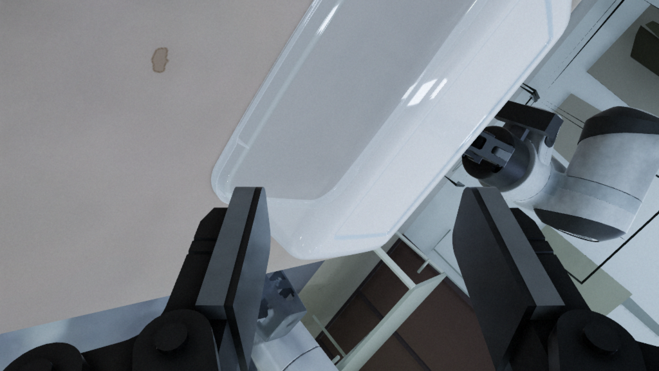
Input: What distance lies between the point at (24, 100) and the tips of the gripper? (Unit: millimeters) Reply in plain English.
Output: The gap from the gripper tips to the point at (24, 100) is around 197 mm.
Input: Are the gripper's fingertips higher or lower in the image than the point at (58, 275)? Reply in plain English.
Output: The gripper's fingertips are higher in the image.
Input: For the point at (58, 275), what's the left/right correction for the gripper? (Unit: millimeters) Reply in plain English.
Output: In the left-right direction, the point at (58, 275) is displaced from the claw by 208 mm to the left.
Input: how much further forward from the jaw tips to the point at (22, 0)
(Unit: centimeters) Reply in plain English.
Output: The axial distance from the jaws to the point at (22, 0) is 11.1 cm.
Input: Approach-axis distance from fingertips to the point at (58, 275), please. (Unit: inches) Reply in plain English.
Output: The gripper's remaining advance to be level with the point at (58, 275) is 4.6 in.
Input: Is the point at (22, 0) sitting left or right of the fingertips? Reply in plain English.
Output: For alignment with the point at (22, 0), the direction of travel is left.
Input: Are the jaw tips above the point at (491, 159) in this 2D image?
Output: No.
